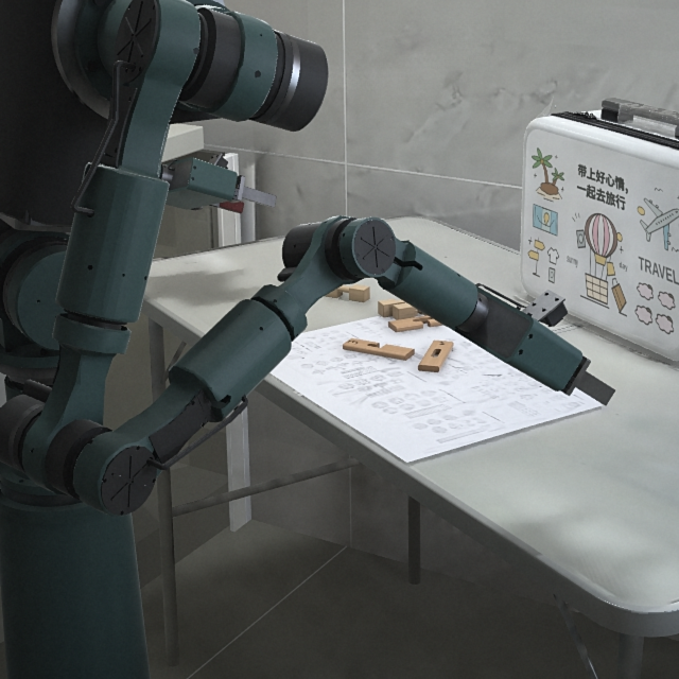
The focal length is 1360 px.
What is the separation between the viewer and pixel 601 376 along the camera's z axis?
1712mm

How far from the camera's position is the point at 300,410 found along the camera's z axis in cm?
164.6

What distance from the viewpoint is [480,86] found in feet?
7.502

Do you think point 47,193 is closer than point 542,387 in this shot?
Yes

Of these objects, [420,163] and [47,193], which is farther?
[420,163]

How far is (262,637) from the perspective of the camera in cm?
244.9

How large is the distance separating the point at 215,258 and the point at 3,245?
31.04 inches

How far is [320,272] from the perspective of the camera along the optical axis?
1.157 metres

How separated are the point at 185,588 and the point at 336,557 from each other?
12.25 inches

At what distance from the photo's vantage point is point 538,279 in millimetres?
1950

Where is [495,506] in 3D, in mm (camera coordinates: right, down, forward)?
(159, 170, 1386)

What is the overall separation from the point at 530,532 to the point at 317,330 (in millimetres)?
617

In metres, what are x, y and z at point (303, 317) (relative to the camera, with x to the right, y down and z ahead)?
(-0.029, -0.018, 1.126)

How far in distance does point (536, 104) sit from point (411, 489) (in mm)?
989

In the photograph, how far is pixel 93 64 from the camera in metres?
1.203

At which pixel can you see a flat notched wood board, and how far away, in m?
[407, 352], 1.766 m

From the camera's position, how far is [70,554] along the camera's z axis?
149.9cm

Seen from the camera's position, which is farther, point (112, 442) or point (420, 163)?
point (420, 163)
